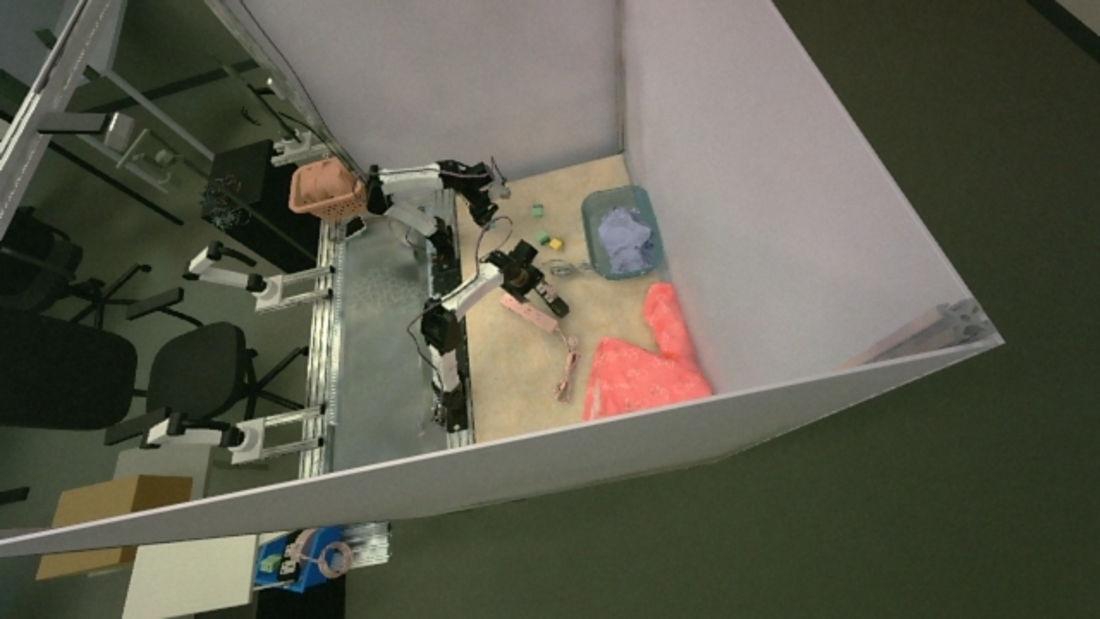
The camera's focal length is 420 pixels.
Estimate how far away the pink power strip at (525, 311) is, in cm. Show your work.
Real size: about 24.4 cm
Edge pixels: (501, 298), (560, 330)
Size in the image = sqrt((560 - 501)^2 + (330 - 298)^2) = 67 px
Depth = focal length * real size / size in the image = 420 * 24.4 / 67 = 153.0 cm
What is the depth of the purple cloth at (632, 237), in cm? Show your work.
Real size: about 18.2 cm
Edge pixels: (599, 242), (652, 235)
Size in the image = sqrt((652 - 599)^2 + (242 - 235)^2) = 53 px
Depth = focal length * real size / size in the image = 420 * 18.2 / 53 = 144.2 cm
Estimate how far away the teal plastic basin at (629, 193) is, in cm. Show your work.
Real size: about 25.6 cm
Edge pixels: (586, 239), (658, 226)
Size in the image = sqrt((658 - 586)^2 + (239 - 226)^2) = 73 px
Depth = focal length * real size / size in the image = 420 * 25.6 / 73 = 147.3 cm
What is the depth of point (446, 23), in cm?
121.2
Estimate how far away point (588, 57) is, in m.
1.38
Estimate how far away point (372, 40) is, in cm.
122.0
